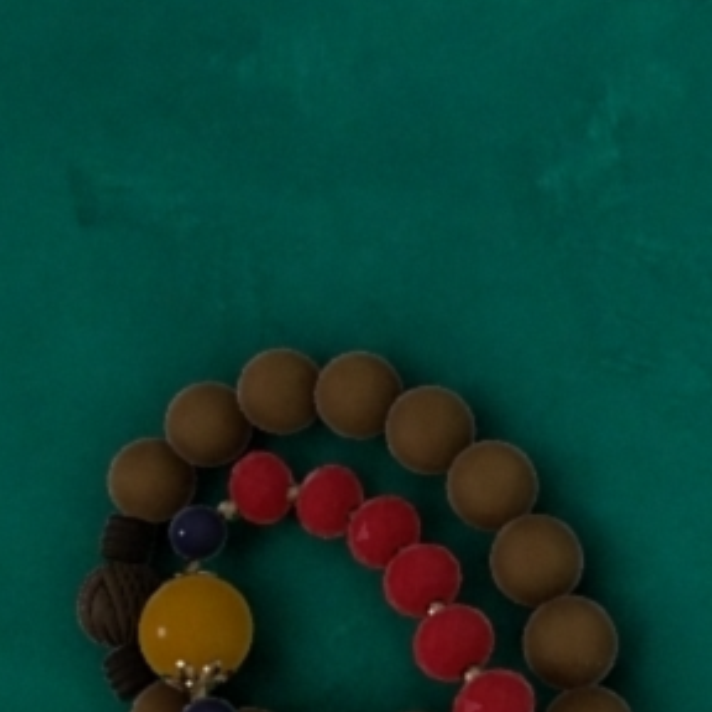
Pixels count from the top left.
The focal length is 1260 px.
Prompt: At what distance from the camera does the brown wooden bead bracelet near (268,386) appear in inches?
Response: 6.9 inches.

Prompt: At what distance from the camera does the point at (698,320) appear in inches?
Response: That's 6.6 inches.

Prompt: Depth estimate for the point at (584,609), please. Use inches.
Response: 6.1 inches.

